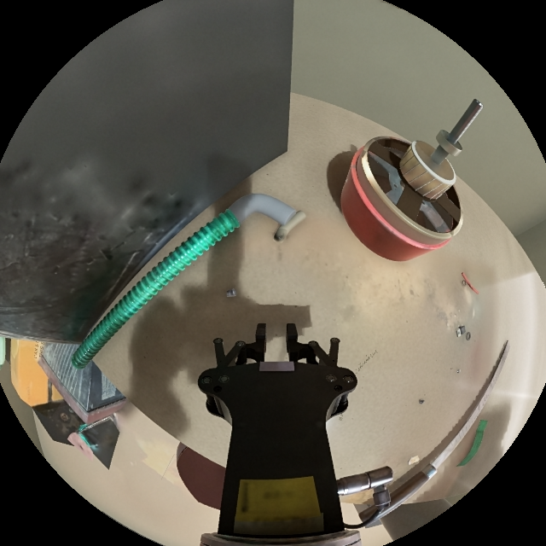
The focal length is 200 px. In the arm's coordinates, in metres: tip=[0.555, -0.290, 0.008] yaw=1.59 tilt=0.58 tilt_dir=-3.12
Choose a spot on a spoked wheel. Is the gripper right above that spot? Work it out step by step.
Spoked wheel: pixel (426, 175)
Going straight down, the gripper lands at: (275, 331)
Offset right in the picture ≈ 0.133 m
Offset up in the picture ≈ 0.122 m
Picture right, in the arm's axes = (cos(yaw), sin(yaw)) = (cos(1.59), sin(1.59)) = (-0.019, 1.000)
Picture up, in the arm's axes = (-sin(yaw), cos(yaw)) = (-1.000, -0.019)
Move = offset right × picture right + offset up × picture up = 0.133 × (-0.019, 1.000) + 0.122 × (-1.000, -0.019) = (-0.125, 0.131) m
Target = tip + move = (0.555, -0.290) + (-0.125, 0.131) = (0.430, -0.159) m
Distance to move = √((-0.125)² + 0.131²) = 0.181 m
Lined up (within 0.02 m)? 0.181 ≥ 0.02, so no
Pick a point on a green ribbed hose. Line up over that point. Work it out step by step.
Green ribbed hose: pixel (152, 282)
Going straight down, the gripper lands at: (275, 331)
Offset right in the picture ≈ -0.130 m
Offset up in the picture ≈ 0.044 m
Picture right, in the arm's axes = (cos(yaw), sin(yaw)) = (cos(1.59), sin(1.59)) = (-0.019, 1.000)
Picture up, in the arm's axes = (-sin(yaw), cos(yaw)) = (-1.000, -0.019)
Move = offset right × picture right + offset up × picture up = -0.130 × (-0.019, 1.000) + 0.044 × (-1.000, -0.019) = (-0.042, -0.131) m
Target = tip + move = (0.555, -0.290) + (-0.042, -0.131) = (0.513, -0.421) m
Distance to move = √((-0.042)² + (-0.131)²) = 0.138 m
Lined up to begin with (within 0.02 m)? 0.138 ≥ 0.02, so no
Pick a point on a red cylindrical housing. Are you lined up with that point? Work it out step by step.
Red cylindrical housing: pixel (352, 200)
Going straight down, the gripper lands at: (275, 331)
Offset right in the picture ≈ 0.082 m
Offset up in the picture ≈ 0.130 m
Picture right, in the arm's axes = (cos(yaw), sin(yaw)) = (cos(1.59), sin(1.59)) = (-0.019, 1.000)
Picture up, in the arm's axes = (-sin(yaw), cos(yaw)) = (-1.000, -0.019)
Move = offset right × picture right + offset up × picture up = 0.082 × (-0.019, 1.000) + 0.130 × (-1.000, -0.019) = (-0.132, 0.080) m
Target = tip + move = (0.555, -0.290) + (-0.132, 0.080) = (0.423, -0.210) m
Distance to move = √((-0.132)² + 0.080²) = 0.154 m
Lined up (within 0.02 m)? 0.154 ≥ 0.02, so no
